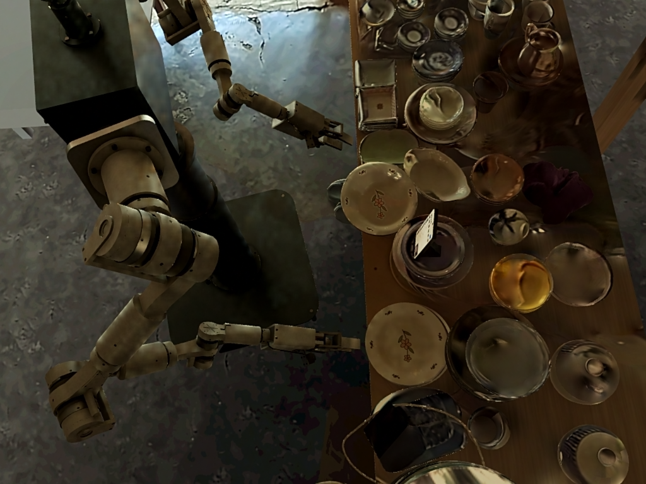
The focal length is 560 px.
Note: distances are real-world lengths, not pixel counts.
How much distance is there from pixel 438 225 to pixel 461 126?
1.016 ft

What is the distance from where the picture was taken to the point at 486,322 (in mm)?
1236

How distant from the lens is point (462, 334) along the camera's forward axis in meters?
1.270

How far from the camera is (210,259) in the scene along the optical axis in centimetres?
81.7

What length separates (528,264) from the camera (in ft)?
4.353

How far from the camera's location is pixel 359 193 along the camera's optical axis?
1438 millimetres

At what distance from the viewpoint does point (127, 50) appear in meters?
0.886

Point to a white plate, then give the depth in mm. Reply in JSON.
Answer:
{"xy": [409, 338], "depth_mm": 1331}

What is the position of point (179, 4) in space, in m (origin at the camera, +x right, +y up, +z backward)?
(-0.350, 0.581, -1.359)

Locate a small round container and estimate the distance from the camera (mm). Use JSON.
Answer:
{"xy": [487, 436], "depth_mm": 1265}

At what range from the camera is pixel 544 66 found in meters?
1.463

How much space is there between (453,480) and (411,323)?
41.8 centimetres

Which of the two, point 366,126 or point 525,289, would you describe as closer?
point 525,289

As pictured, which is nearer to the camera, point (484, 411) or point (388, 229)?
point (484, 411)

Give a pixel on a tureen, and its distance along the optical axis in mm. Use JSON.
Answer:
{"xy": [588, 372], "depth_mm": 1190}

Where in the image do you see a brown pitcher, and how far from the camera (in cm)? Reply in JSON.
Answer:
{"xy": [542, 41], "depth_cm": 147.1}

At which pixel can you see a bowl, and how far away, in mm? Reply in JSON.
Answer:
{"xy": [448, 103], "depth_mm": 1499}

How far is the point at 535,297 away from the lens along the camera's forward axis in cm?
130.4

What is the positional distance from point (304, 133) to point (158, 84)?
465 mm

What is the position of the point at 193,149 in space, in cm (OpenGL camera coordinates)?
(-29.1, 20.9, -124.9)

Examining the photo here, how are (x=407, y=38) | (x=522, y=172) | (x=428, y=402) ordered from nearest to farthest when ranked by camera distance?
(x=428, y=402), (x=522, y=172), (x=407, y=38)

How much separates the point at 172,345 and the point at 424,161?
31.25 inches
